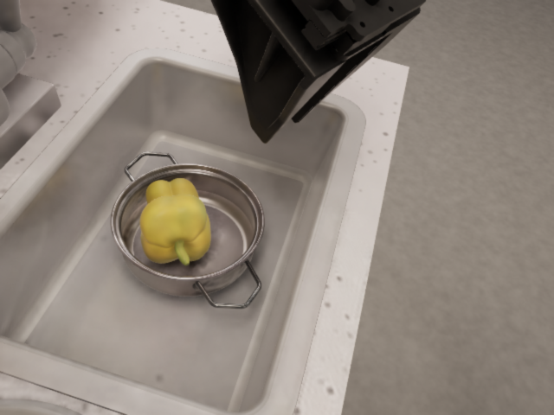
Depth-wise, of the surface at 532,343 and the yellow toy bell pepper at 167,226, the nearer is the yellow toy bell pepper at 167,226.
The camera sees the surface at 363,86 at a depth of 0.407 m.
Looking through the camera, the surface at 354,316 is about 0.269 m away.
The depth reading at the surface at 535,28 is 1.863 m.
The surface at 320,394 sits 0.239 m from the camera.
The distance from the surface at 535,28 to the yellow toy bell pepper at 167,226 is 1.950 m.
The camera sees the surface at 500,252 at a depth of 1.134 m.
